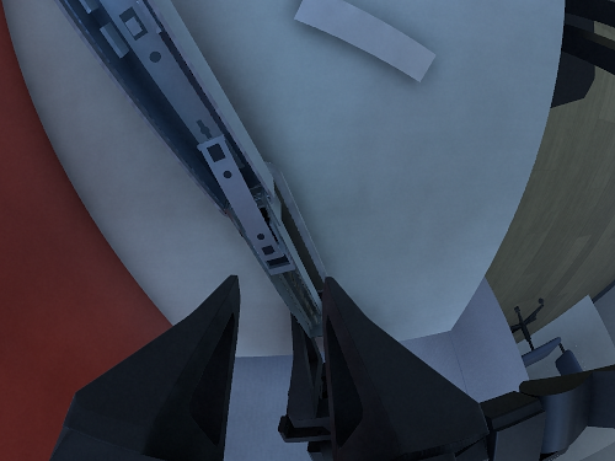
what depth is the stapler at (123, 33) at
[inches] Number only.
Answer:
2.1
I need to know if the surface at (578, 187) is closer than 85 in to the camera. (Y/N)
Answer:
Y
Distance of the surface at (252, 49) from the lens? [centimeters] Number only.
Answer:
8.7
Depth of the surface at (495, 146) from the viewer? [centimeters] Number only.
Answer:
11.8
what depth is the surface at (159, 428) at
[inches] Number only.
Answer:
1.4
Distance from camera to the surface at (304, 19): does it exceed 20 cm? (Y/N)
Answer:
N
